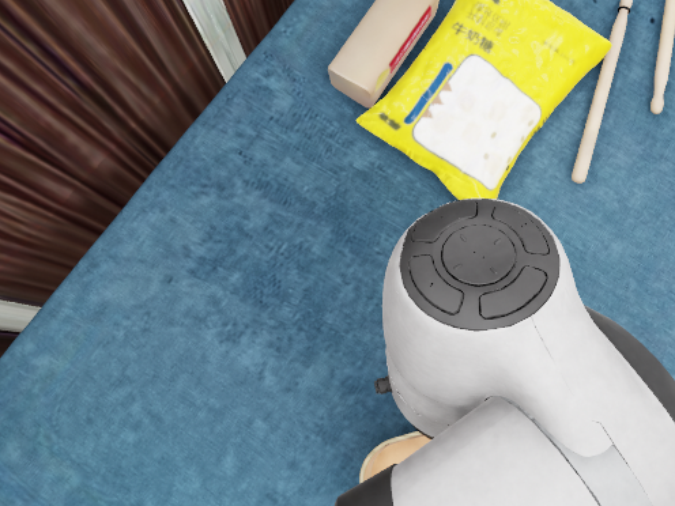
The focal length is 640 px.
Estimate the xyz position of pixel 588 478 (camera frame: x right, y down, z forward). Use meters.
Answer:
(0.101, 0.089, 0.258)

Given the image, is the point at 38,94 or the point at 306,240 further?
the point at 38,94

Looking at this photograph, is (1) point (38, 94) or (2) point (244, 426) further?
(1) point (38, 94)

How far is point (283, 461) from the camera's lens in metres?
0.643

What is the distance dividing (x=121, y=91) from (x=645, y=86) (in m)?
0.644

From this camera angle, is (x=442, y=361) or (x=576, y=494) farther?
(x=442, y=361)

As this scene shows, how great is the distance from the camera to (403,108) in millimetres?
631

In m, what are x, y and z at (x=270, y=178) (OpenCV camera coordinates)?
(-0.069, -0.080, 0.680)

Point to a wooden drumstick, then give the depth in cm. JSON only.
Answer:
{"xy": [598, 113], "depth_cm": 66.0}

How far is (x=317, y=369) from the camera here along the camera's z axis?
653 millimetres

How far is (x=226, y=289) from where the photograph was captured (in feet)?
2.188

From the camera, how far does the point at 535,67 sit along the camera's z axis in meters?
0.646

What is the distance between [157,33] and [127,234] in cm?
27.6

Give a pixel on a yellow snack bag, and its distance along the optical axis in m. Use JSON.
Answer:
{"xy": [486, 56], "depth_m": 0.637}

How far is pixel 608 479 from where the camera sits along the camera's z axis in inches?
10.10

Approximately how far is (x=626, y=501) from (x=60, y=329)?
0.564 m

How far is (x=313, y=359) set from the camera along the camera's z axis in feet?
2.145

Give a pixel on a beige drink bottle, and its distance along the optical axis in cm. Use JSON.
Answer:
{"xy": [351, 64], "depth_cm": 63.6}

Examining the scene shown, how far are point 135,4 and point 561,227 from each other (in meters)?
0.532

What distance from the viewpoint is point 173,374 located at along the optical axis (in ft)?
2.160
